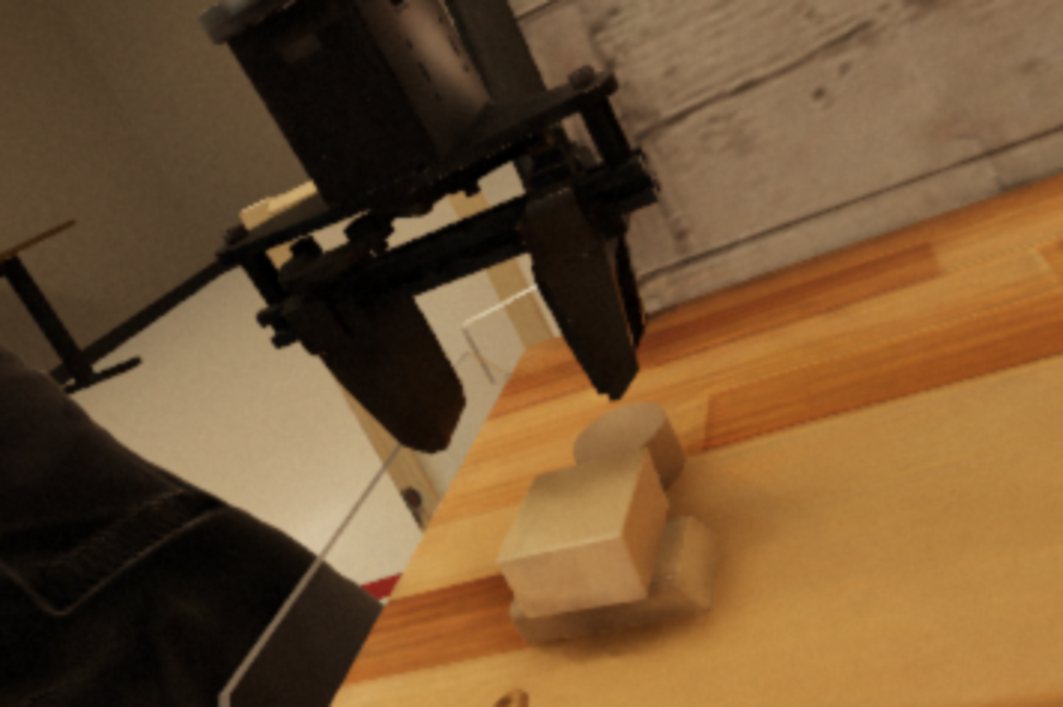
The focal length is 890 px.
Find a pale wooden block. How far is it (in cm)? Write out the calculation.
Location: (547, 547)
Opposite edges: (496, 558), (665, 518)
Apparent size = sqrt((665 - 496)**2 + (558 - 518)**2) = 174 px
Actual size ~ 3.8 cm
Depth = focal length * actual size / apparent size = 890 * 3.8 / 174 = 19.4 cm
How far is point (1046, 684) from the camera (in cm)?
13.5
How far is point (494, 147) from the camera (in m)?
0.178
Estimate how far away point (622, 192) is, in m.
0.185
